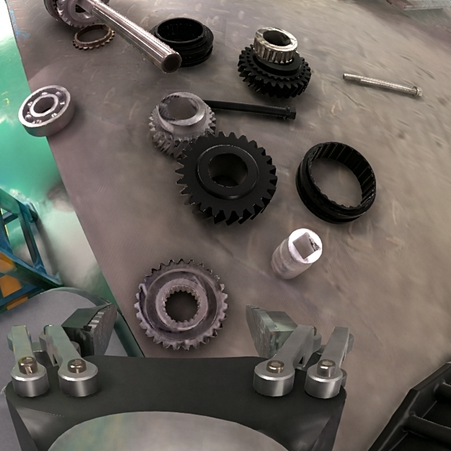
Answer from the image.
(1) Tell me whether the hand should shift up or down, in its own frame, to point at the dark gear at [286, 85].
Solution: Up.
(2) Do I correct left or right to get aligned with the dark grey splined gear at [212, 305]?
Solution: Right.
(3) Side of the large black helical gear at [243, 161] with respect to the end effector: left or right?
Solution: Right.
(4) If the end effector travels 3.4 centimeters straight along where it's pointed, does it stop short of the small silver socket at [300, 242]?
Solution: Nope.
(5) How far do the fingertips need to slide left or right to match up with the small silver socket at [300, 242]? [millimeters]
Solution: Right: 78 millimeters.
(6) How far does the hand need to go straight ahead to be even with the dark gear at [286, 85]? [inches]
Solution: Approximately 3 inches.
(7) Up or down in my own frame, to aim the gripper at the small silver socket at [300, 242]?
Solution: Up.
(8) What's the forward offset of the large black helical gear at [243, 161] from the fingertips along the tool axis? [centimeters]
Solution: Approximately 3 centimeters.
